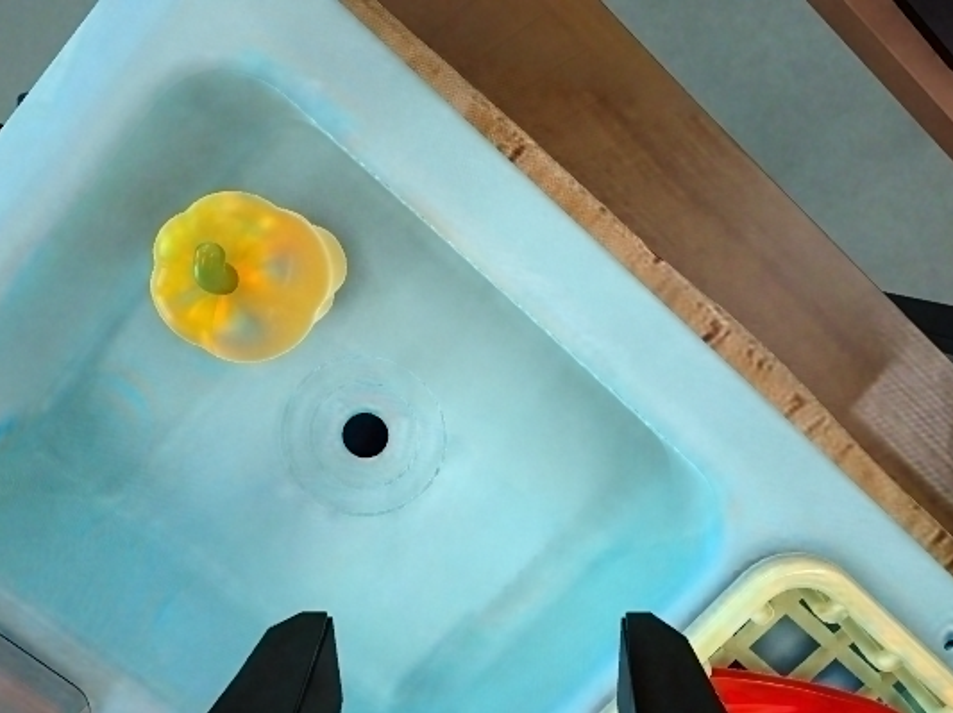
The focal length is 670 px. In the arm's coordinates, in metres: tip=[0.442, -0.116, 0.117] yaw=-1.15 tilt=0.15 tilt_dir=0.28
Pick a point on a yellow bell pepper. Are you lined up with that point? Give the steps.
Yellow bell pepper: pixel (222, 304)
Spot straight below the gripper: (496, 446)
Gap right in the image ≈ -0.071 m
Gap up in the image ≈ 0.061 m
Image right, in the arm's axes = (cos(yaw), sin(yaw)) = (cos(-1.15), sin(-1.15)) = (0.408, -0.913)
Image up, in the arm's axes = (-sin(yaw), cos(yaw)) = (0.913, 0.408)
Move = gap right * image right + gap up * image up = -0.071 * (0.408, -0.913) + 0.061 * (0.913, 0.408) = (0.027, 0.090) m
New position = tip + move = (0.442, -0.116) + (0.027, 0.090) = (0.469, -0.026) m
Distance to move = sqrt(0.027^2 + 0.090^2) = 0.094 m
Lined up (within 0.02 m)? 0.094 >= 0.02, so no
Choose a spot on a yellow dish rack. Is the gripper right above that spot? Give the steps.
Yellow dish rack: pixel (712, 633)
Spot straight below the gripper: (496, 446)
Gap right in the image ≈ 0.064 m
Gap up in the image ≈ -0.035 m
Image right, in the arm's axes = (cos(yaw), sin(yaw)) = (cos(-1.15), sin(-1.15)) = (0.408, -0.913)
Image up, in the arm's axes = (-sin(yaw), cos(yaw)) = (0.913, 0.408)
Move = gap right * image right + gap up * image up = 0.064 * (0.408, -0.913) + (-0.035) * (0.913, 0.408) = (-0.006, -0.073) m
New position = tip + move = (0.442, -0.116) + (-0.006, -0.073) = (0.436, -0.189) m
Distance to move = sqrt((-0.006)^2 + (-0.073)^2) = 0.073 m
Lined up (within 0.02 m)? 0.073 >= 0.02, so no
